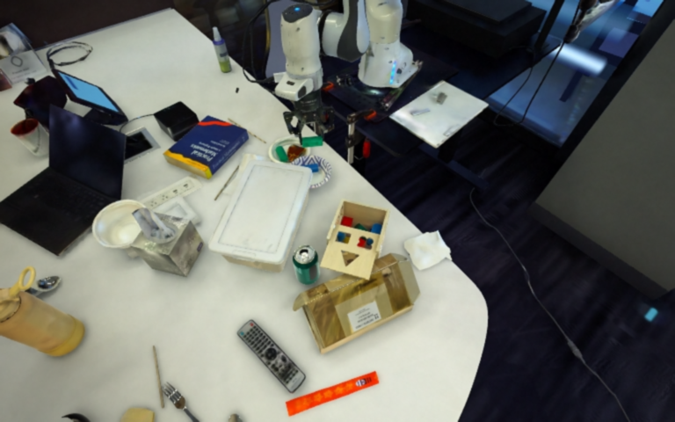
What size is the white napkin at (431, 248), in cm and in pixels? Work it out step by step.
Real span: about 11.2 cm
Edge pixels: (410, 255), (445, 244)
Span in pixels = sqrt((445 - 410)^2 + (255 - 244)^2) = 37 px
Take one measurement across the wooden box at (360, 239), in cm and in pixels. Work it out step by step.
Real span: about 14.0 cm
Edge pixels: (328, 232), (382, 245)
Span in pixels = sqrt((382 - 328)^2 + (245 - 232)^2) = 56 px
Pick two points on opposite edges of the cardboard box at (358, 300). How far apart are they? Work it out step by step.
Real span: about 29.0 cm
Edge pixels: (308, 325), (413, 274)
Span in pixels = sqrt((413 - 308)^2 + (325 - 274)^2) = 117 px
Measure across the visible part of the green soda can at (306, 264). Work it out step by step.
Real span: about 6.5 cm
Edge pixels: (293, 266), (318, 263)
Span in pixels = sqrt((318 - 293)^2 + (266 - 263)^2) = 25 px
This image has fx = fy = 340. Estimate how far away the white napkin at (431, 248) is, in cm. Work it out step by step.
Depth = focal length * real span / span in pixels = 340 * 11.2 / 37 = 102.9 cm
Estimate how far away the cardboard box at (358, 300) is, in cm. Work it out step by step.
Depth = focal length * real span / span in pixels = 340 * 29.0 / 117 = 84.3 cm
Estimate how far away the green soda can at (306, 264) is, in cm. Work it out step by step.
Depth = focal length * real span / span in pixels = 340 * 6.5 / 25 = 88.4 cm
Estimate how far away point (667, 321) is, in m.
1.639
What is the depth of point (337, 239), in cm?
97.8
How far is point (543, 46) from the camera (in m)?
1.385
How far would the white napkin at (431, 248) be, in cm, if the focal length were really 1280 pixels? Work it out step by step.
Depth = focal length * real span / span in pixels = 1280 * 11.2 / 37 = 387.5 cm
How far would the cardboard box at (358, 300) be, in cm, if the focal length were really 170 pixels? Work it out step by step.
Depth = focal length * real span / span in pixels = 170 * 29.0 / 117 = 42.1 cm
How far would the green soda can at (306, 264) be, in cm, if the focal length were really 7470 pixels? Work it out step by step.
Depth = focal length * real span / span in pixels = 7470 * 6.5 / 25 = 1942.2 cm
